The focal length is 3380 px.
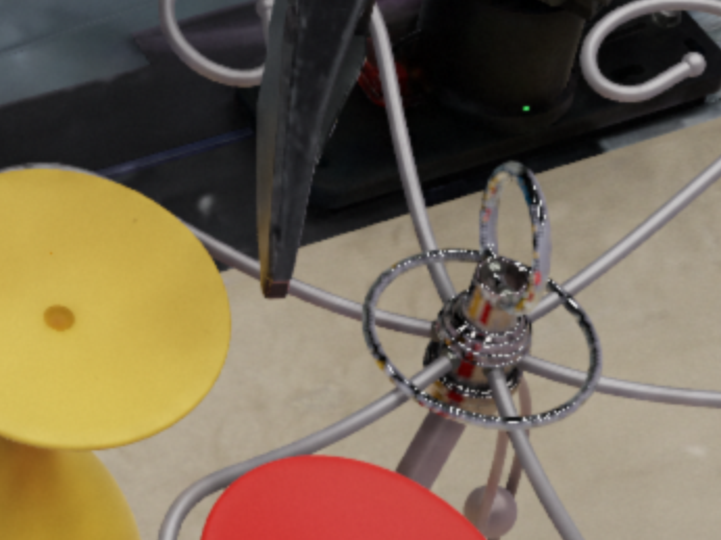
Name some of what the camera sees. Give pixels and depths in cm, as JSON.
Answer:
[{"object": "yellow wine glass", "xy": [67, 292], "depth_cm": 75.1}, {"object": "silver wine glass rack", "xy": [459, 397], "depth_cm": 78.3}]

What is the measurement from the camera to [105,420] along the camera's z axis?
72.8 centimetres

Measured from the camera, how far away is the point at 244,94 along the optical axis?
4.242 ft

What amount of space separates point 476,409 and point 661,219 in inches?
2.73

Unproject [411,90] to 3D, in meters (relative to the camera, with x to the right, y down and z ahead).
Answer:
(0.020, -0.070, 1.313)

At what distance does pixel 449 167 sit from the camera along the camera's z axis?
1294 millimetres

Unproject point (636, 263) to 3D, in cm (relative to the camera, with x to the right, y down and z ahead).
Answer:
(10.5, -0.2, 128.7)

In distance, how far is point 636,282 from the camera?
128.0 cm

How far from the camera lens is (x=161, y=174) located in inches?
50.36

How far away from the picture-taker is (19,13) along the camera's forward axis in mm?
1326

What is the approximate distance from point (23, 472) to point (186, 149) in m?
0.515

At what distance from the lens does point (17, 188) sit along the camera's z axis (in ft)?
2.491

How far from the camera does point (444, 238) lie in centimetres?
127.8

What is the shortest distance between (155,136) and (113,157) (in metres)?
0.021
